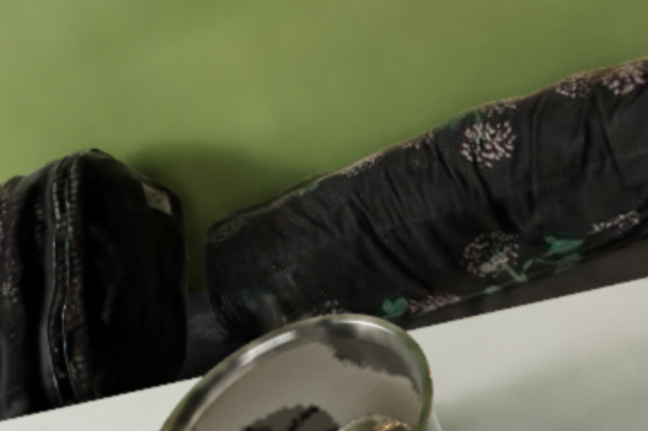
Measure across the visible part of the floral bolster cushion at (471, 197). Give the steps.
Actual span ≈ 27.1 cm
Edges: (443, 122), (503, 283)
Span in pixels = √((503 - 443)² + (283 - 122)²) = 172 px
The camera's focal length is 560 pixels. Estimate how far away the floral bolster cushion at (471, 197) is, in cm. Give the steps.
Depth = focal length · actual span / span in pixels = 560 · 27.1 / 172 = 88.2 cm
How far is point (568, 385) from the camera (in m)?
0.380
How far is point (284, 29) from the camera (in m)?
0.948
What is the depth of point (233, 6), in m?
0.944
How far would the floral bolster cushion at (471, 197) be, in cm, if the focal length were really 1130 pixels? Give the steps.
Depth = focal length · actual span / span in pixels = 1130 · 27.1 / 172 = 178.0 cm
